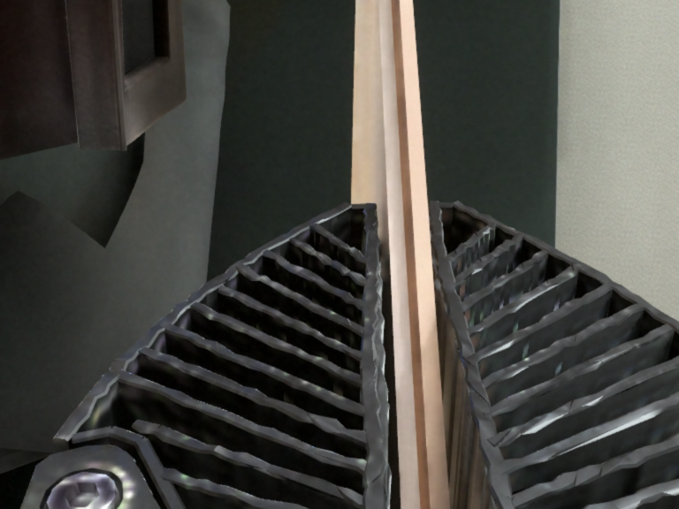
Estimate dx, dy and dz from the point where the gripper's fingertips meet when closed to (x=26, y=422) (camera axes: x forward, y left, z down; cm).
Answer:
(76.3, 34.6, 17.8)

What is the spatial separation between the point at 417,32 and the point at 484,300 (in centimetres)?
171.4

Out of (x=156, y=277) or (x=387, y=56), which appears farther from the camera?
(x=156, y=277)

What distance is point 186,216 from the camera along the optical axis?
4.627 ft

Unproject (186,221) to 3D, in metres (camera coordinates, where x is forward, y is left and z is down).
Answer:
(1.412, 0.271, -0.059)

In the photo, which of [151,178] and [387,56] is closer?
[387,56]

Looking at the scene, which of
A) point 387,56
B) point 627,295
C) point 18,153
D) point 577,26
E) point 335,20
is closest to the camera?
point 627,295

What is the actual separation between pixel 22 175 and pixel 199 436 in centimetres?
85.0

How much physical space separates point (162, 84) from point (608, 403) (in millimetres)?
620

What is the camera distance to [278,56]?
1717 millimetres

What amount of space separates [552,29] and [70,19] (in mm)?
1393

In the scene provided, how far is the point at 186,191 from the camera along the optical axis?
4.618 feet

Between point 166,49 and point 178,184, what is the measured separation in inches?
26.94

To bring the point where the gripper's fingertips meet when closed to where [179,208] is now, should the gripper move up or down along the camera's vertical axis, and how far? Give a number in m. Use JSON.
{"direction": "up", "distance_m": 0.081}

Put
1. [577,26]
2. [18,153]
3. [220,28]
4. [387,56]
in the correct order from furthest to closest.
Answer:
[577,26] > [220,28] > [18,153] > [387,56]

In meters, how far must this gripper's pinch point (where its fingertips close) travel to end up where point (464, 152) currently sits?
1.618

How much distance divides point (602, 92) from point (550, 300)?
6.414 feet

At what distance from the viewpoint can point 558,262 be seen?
0.277 feet

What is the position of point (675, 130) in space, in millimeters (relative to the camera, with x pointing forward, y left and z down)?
(1885, -791, -293)

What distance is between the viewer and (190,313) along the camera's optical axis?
7.7 cm

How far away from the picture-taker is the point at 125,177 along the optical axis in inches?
47.79

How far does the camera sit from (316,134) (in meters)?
1.697

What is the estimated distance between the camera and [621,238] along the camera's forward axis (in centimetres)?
186.0

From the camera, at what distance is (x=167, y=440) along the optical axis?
61 millimetres

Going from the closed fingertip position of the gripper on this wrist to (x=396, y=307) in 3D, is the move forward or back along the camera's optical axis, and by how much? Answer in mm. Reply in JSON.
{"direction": "back", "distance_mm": 23}

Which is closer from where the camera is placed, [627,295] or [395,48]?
[627,295]

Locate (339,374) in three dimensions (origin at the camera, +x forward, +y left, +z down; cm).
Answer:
(6.8, 0.0, 1.0)
